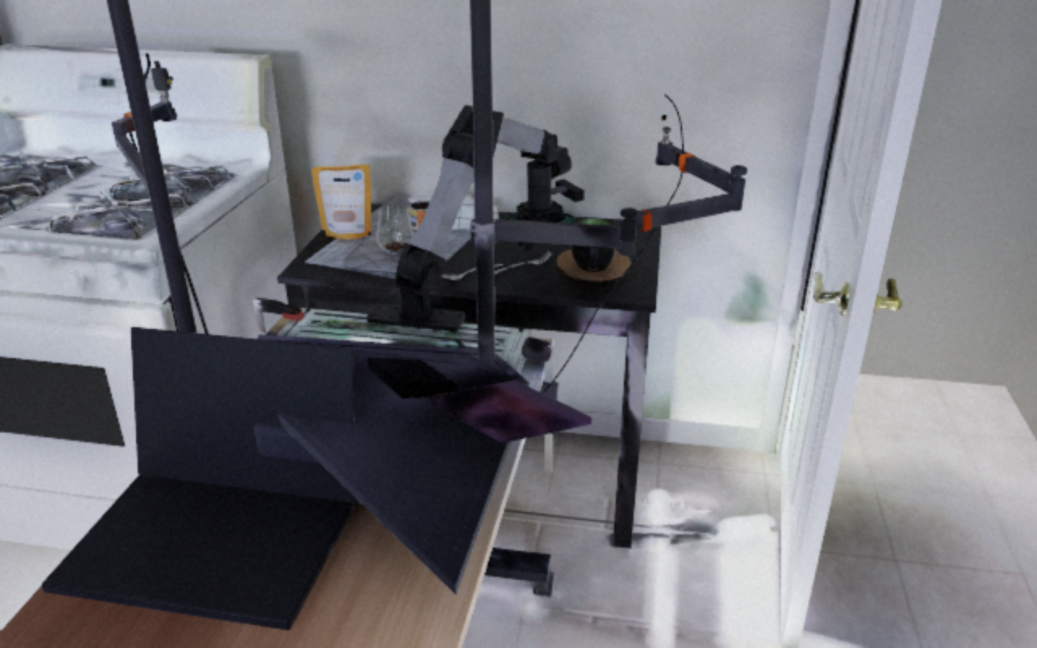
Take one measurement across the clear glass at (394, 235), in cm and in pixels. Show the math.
Real span: about 12.6 cm
Endpoints: (394, 206), (394, 254)
Apparent span = 254 - 206 = 48 px
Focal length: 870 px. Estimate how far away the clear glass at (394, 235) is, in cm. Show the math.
Depth = focal length * real span / apparent span = 870 * 12.6 / 48 = 228.4 cm
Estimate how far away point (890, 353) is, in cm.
303.4
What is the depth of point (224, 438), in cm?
138.8
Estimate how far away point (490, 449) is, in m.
1.282
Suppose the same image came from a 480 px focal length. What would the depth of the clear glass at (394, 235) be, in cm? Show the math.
Depth = focal length * real span / apparent span = 480 * 12.6 / 48 = 126.0 cm
